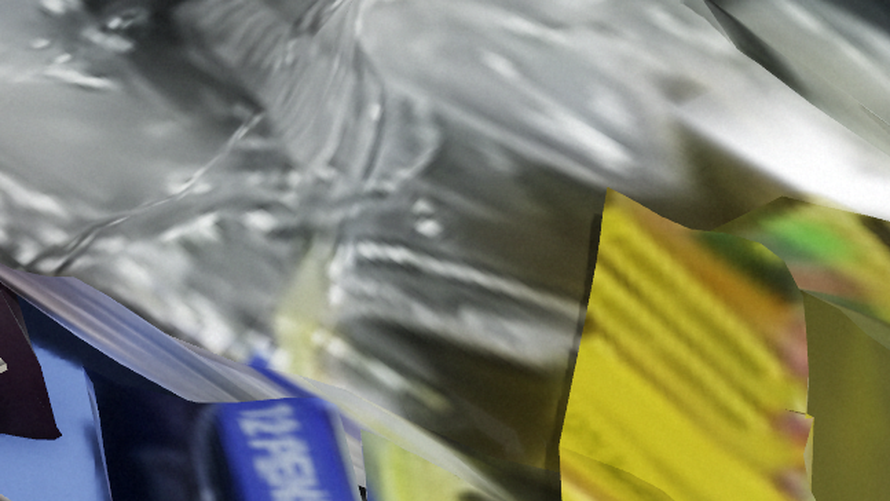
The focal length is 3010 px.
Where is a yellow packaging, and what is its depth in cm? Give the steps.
Position in the image: (722, 489)
Edges: (561, 437), (812, 424)
Apparent size = √((812 − 561)² + (437 − 424)²) = 251 px
Real size ≈ 5.4 cm
Depth = focal length × real size / apparent size = 3010 × 5.4 / 251 = 64.8 cm
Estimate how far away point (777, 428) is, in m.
0.613
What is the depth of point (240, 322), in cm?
70.3
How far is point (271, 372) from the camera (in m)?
0.698
